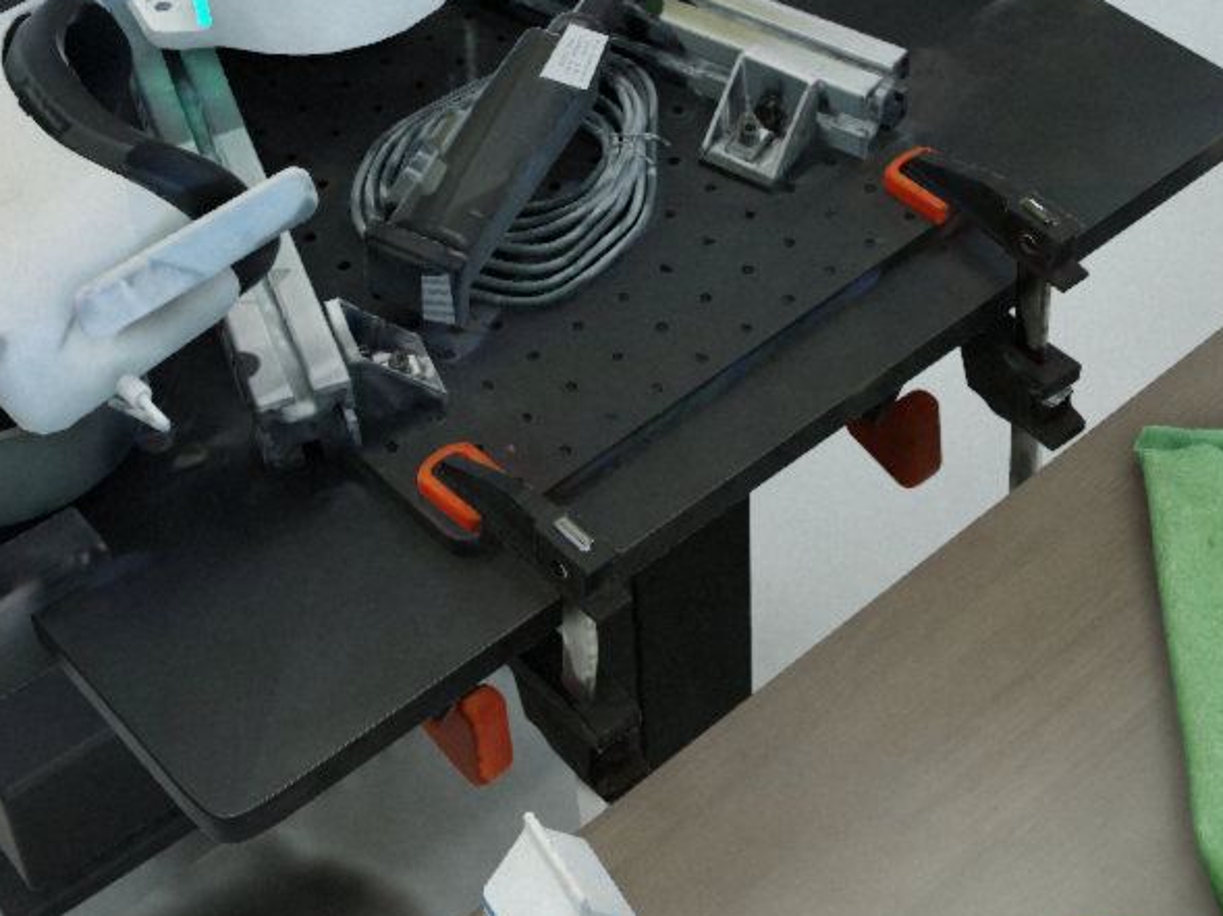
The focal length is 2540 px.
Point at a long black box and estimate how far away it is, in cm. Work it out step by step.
Position in the image: (509, 117)
Opposite edges: (486, 77), (623, 251)
Size in pixels = √((623 − 486)² + (251 − 77)²) = 221 px
Actual size ≈ 9.8 cm
Depth = focal length × actual size / size in pixels = 2540 × 9.8 / 221 = 112.6 cm
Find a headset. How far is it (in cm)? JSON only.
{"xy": [9, 123], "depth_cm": 98.1}
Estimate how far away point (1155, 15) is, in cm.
245.8
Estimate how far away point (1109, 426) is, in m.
1.077
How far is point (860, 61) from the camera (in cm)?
115.8
